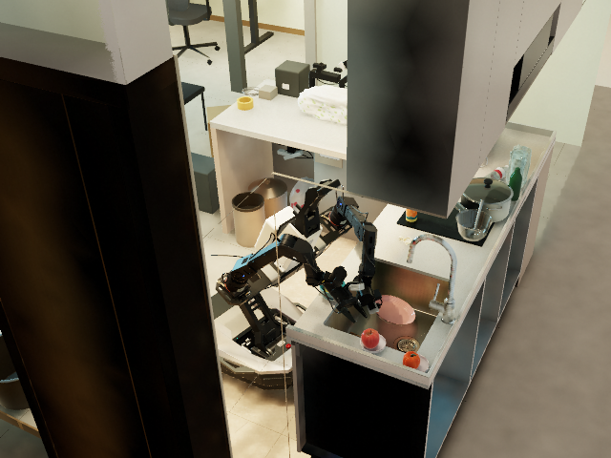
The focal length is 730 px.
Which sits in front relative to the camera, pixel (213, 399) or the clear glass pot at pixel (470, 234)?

Pixel (213, 399).

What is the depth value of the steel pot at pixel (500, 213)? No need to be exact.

Approx. 11 feet.

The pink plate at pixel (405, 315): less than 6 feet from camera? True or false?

False.

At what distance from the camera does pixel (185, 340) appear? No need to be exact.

Approx. 7 feet.

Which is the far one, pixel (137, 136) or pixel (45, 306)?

Pixel (45, 306).

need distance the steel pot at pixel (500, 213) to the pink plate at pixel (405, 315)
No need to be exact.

Approx. 2 feet.

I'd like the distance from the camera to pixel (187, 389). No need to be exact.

Approx. 8 feet.

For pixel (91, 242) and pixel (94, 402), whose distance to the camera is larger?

Pixel (94, 402).

